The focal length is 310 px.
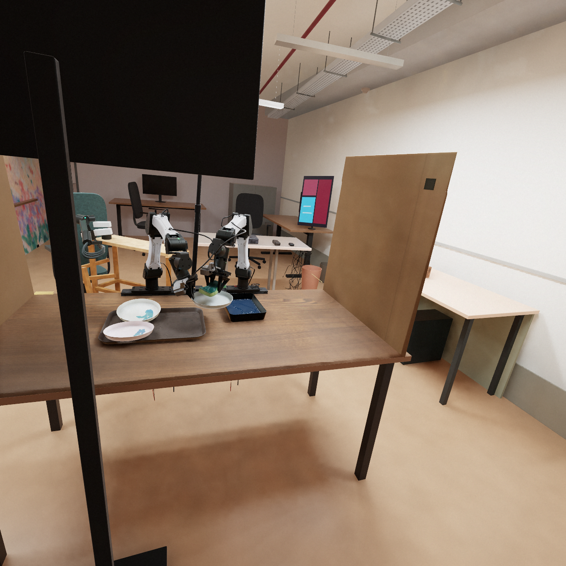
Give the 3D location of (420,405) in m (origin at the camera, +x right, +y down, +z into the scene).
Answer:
(0.980, 0.872, 2.243)

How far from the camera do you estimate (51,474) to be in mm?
1491

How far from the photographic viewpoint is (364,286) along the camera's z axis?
1615 millimetres

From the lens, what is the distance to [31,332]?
4.043 ft

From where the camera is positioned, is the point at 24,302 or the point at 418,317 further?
the point at 418,317

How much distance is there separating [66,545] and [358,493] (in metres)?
1.266

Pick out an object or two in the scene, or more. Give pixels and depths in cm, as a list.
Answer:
- white dirty plate (144, 306): 149.0 cm
- black tray (240, 313): 157.0 cm

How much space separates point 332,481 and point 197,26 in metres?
1.873

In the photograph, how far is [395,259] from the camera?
139.0 cm

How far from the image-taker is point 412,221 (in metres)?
1.287

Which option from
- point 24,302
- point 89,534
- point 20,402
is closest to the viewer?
point 20,402

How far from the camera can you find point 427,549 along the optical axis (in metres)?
1.346

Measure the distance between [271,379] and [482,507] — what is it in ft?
4.566

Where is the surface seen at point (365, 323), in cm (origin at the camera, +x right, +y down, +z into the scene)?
(42.3, 21.0, 161.1)

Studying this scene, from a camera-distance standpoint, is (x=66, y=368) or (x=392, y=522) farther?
(x=392, y=522)

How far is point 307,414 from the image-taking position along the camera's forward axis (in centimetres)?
204.5

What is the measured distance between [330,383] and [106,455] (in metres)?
1.487

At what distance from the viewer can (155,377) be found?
3.446 ft
